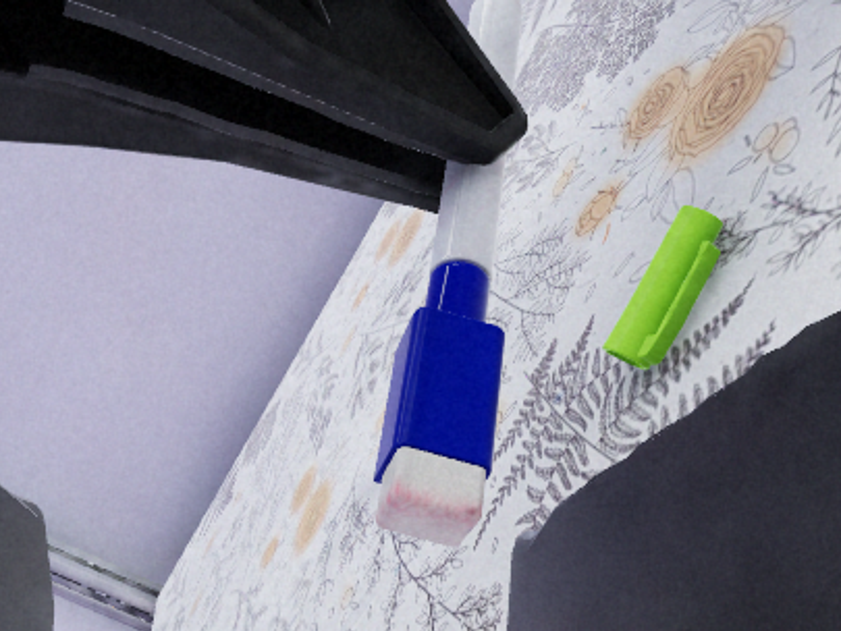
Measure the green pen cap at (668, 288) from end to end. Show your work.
Physical span: about 4.2 cm
Edge pixels: (627, 362), (711, 214)
Span in pixels = sqrt((711 - 627)^2 + (362 - 214)^2) = 170 px
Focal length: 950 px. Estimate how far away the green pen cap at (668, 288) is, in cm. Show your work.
Depth = focal length * physical span / span in pixels = 950 * 4.2 / 170 = 23.5 cm
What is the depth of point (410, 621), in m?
0.305
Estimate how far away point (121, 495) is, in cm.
76.5
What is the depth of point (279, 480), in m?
0.562
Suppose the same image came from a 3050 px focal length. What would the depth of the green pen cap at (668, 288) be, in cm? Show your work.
Depth = focal length * physical span / span in pixels = 3050 * 4.2 / 170 = 75.4 cm
